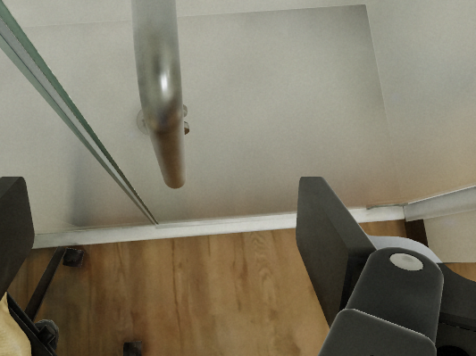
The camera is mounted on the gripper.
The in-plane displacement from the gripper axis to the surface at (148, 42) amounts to 0.9cm to the left and 3.9cm up.
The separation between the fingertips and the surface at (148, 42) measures 6.9cm.
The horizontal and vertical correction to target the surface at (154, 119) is 0.8cm to the left and 0.6cm up.
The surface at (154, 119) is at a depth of 18.0cm.
